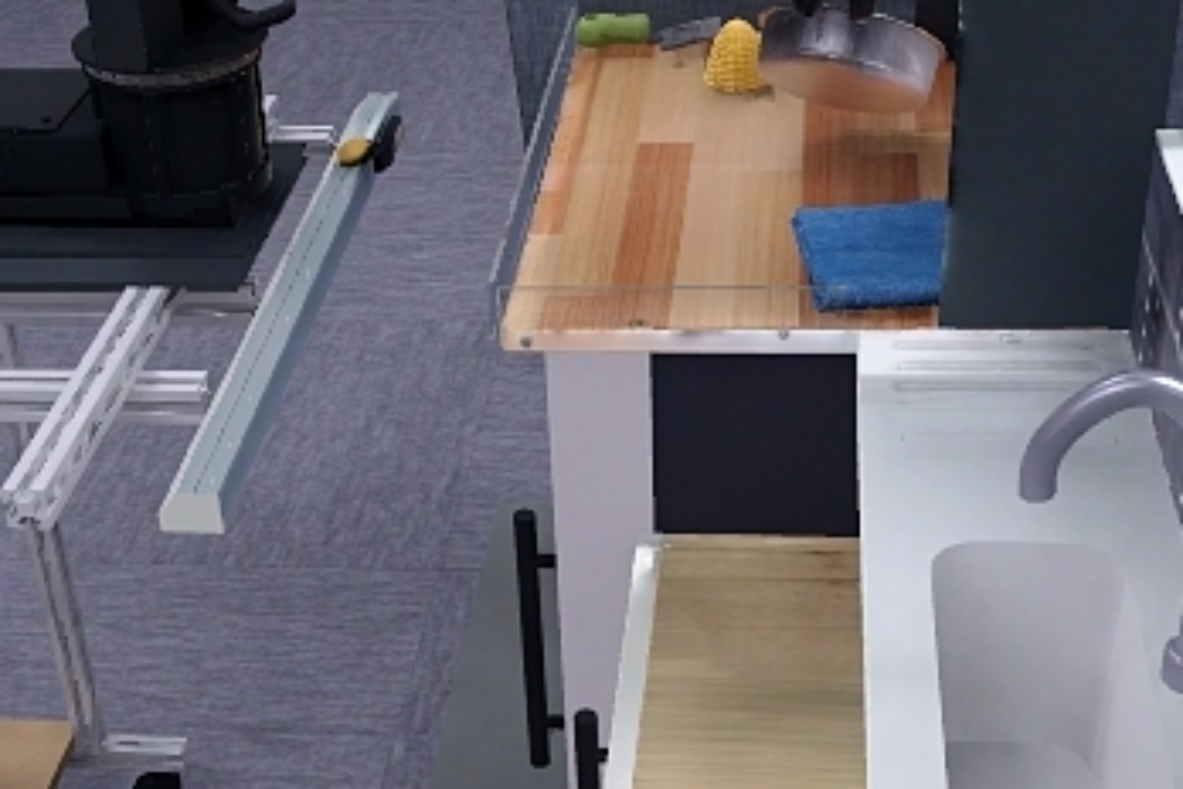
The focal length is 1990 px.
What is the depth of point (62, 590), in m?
1.464
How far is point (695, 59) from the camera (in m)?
1.221
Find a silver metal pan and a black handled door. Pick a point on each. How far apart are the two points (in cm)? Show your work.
Silver metal pan: pixel (868, 79), depth ≈ 102.1 cm
Black handled door: pixel (532, 573), depth ≈ 106.0 cm
Gap in the image plane ≈ 30.5 cm
Depth gap = 106.0 − 102.1 = 3.9 cm
Distance = √(gap in the image plane² + depth gap²) = √(30.5² + 3.9²) = 30.7 cm
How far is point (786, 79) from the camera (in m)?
1.062
